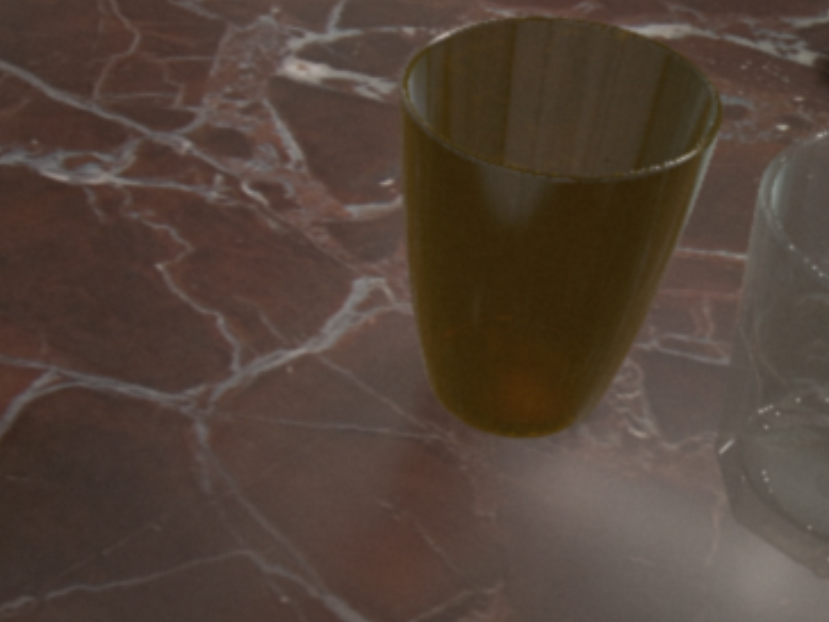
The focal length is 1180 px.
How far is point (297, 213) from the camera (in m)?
0.415
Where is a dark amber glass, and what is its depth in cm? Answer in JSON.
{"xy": [545, 226], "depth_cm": 26.8}
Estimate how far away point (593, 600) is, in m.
0.294
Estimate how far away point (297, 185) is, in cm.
42.7
